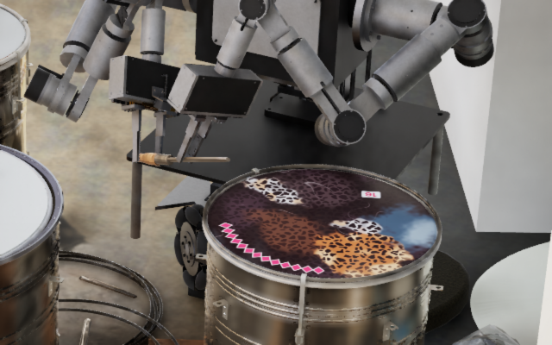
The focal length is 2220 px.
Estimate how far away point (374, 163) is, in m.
4.34
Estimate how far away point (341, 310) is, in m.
3.73
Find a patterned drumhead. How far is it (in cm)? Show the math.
Position in the image: (255, 234)
Edges: (202, 217), (441, 234)
Size in the image = sqrt((441 - 202)^2 + (234 - 217)^2) = 240 px
Real size ≈ 41.5 cm
Distance from the camera = focal length * real size / size in the image = 2220 * 41.5 / 240 = 383.9 cm
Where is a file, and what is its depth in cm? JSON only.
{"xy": [169, 160], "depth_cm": 399.2}
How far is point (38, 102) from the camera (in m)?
4.19
